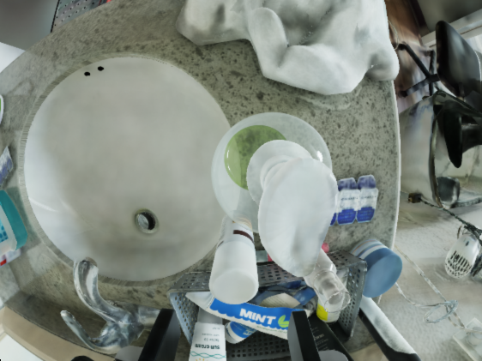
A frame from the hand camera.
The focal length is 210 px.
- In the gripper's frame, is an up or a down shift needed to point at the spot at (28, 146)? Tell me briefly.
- Shift up.
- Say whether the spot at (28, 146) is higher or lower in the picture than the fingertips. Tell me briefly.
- In the picture, the spot at (28, 146) appears higher than the fingertips.
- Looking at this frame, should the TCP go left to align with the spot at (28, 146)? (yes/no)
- yes
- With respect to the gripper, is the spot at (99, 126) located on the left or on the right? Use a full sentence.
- In the photo, the spot at (99, 126) is found to the left of the gripper.
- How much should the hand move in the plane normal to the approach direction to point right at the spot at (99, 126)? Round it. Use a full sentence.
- It's 27 centimeters left and 13 centimeters up in the gripper's frame.
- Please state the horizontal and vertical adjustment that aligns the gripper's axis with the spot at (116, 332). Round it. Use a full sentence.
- The end effector points straight at the spot at (116, 332) after shifting 17 centimeters left and 17 centimeters down.
